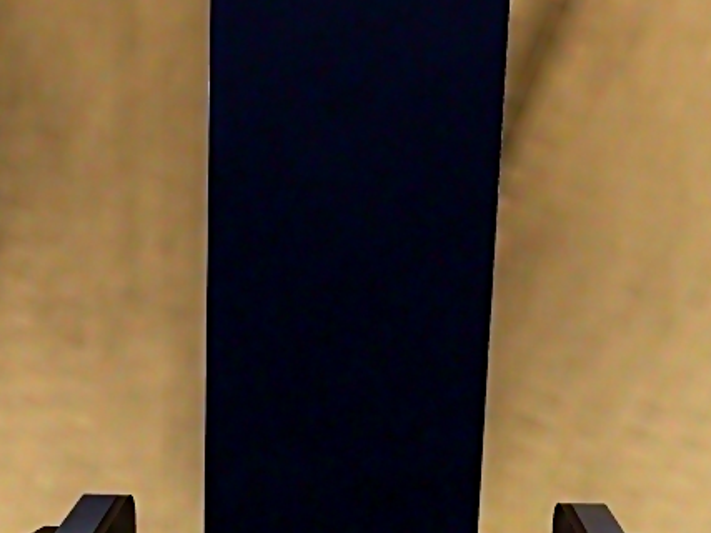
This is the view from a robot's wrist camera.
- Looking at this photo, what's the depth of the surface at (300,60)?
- 4.6 inches.
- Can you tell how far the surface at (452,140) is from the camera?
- 4.7 inches.
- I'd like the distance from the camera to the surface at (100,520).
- 5.4 inches.
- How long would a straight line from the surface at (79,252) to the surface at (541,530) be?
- 4.3 inches.
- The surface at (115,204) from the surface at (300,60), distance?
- 3.6 inches.
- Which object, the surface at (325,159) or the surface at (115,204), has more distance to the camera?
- The surface at (115,204).
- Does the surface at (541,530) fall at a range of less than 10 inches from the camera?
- Yes.
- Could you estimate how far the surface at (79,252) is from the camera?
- 7.8 inches.
